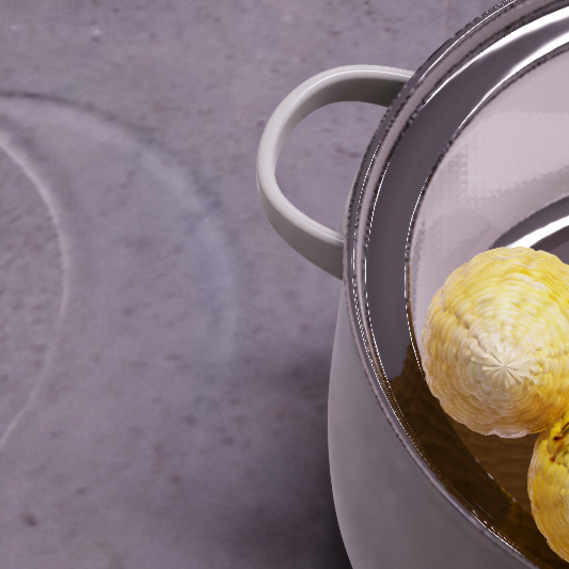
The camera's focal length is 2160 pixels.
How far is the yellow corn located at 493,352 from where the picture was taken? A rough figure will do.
51 cm.

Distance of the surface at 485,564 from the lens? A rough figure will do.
57 cm.

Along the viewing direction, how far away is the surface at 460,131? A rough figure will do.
65 cm.

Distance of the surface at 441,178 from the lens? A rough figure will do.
65 cm.

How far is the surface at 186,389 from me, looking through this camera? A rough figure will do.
75 cm.

